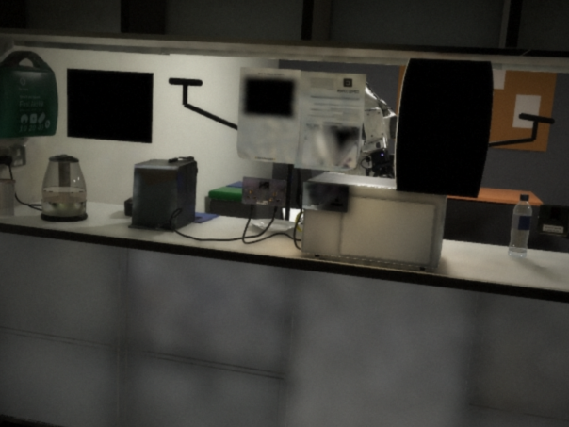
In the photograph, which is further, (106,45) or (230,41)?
(106,45)

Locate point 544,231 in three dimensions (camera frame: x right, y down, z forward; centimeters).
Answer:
(75.9, 5.2, 179.8)

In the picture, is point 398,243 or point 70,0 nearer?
point 398,243

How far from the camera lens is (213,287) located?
6.881 ft

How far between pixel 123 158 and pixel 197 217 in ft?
3.363

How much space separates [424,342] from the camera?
1.944 meters

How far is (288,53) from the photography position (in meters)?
2.162

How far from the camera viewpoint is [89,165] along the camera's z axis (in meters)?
3.053

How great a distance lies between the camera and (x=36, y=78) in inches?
94.17

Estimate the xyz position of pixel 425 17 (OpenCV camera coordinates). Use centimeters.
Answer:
(46.3, -64.4, 203.7)

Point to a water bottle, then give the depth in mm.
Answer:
(524, 207), 2158 mm

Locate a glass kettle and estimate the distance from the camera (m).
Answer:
(58,205), 2.321 m

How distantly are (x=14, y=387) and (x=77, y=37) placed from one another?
1332mm

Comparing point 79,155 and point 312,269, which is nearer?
point 312,269

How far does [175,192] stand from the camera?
7.430 feet

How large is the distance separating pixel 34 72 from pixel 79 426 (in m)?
1.356

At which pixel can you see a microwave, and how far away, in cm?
[418,217], 188.4 cm

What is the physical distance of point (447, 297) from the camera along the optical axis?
190.3 centimetres

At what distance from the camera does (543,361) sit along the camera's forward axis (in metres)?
1.861

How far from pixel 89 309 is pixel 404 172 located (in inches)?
48.14
